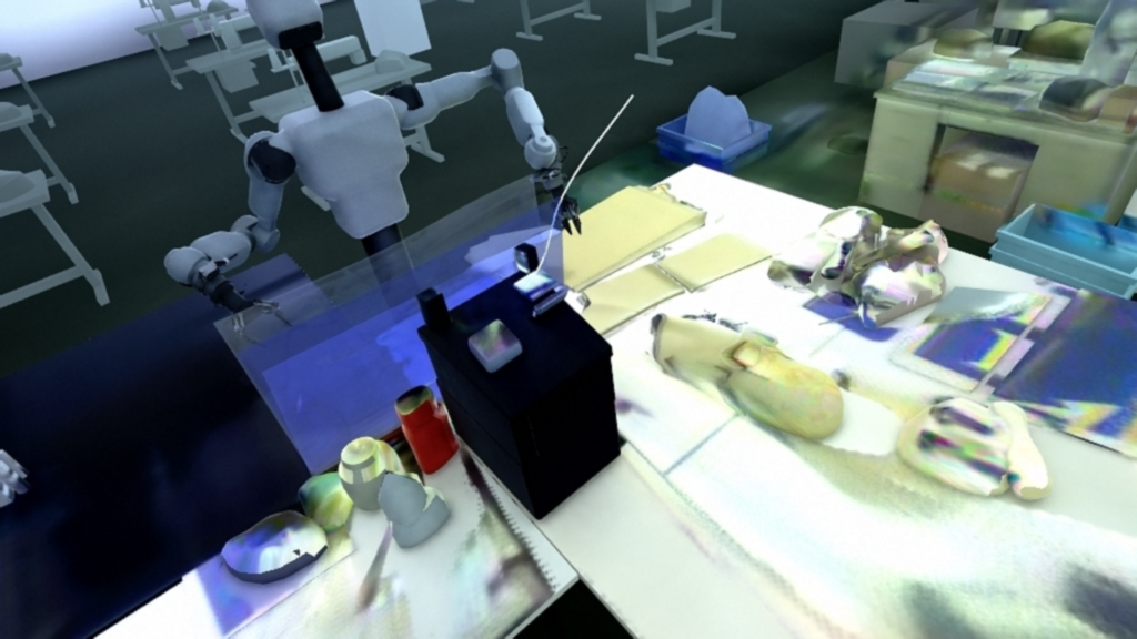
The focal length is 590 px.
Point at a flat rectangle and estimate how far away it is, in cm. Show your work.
Pixel: (941, 354)
Edges: (940, 302), (1002, 355)
Size in pixels = sqrt((1002 - 940)^2 + (355 - 302)^2) = 82 px
True size: about 22.2 cm
Distance from the camera = focal length * true size / size in pixels = 590 * 22.2 / 82 = 159.7 cm
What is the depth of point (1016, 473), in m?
1.16
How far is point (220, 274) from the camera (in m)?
1.57
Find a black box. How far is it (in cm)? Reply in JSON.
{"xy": [541, 430], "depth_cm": 114.5}
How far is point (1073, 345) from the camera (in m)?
1.46
